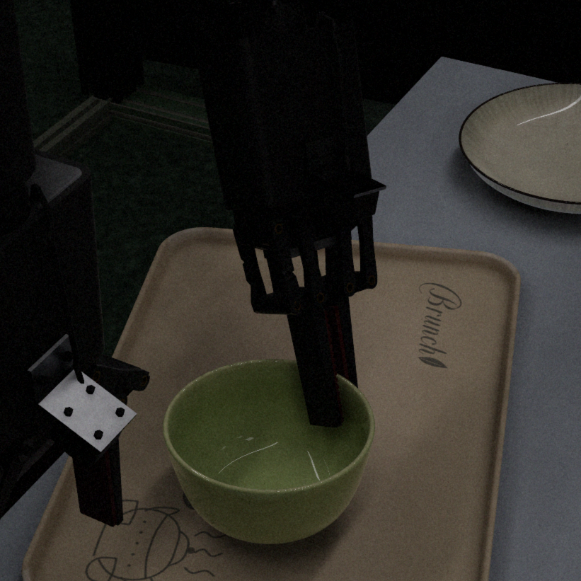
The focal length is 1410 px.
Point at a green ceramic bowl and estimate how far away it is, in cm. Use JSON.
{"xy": [237, 417], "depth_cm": 86.9}
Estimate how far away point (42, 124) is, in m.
2.433
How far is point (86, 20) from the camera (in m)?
2.322
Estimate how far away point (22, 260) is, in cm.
54.8
